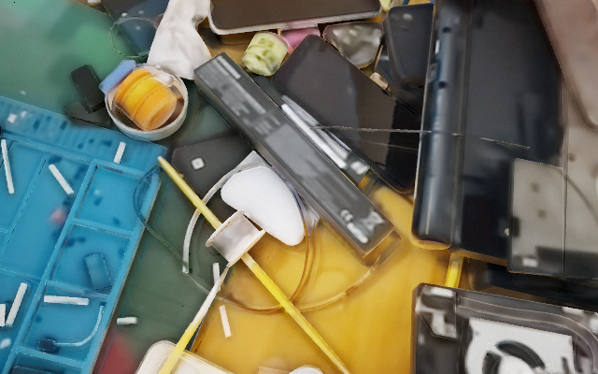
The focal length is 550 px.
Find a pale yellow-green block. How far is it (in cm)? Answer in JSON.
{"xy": [263, 46], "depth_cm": 47.2}
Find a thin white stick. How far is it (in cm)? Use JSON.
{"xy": [9, 189], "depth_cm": 41.4}
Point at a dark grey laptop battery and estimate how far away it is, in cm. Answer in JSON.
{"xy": [332, 170], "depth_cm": 43.5}
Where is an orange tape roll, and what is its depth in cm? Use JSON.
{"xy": [143, 95], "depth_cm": 42.5}
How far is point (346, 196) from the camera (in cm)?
42.9
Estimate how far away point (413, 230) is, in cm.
41.2
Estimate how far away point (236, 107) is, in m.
0.437
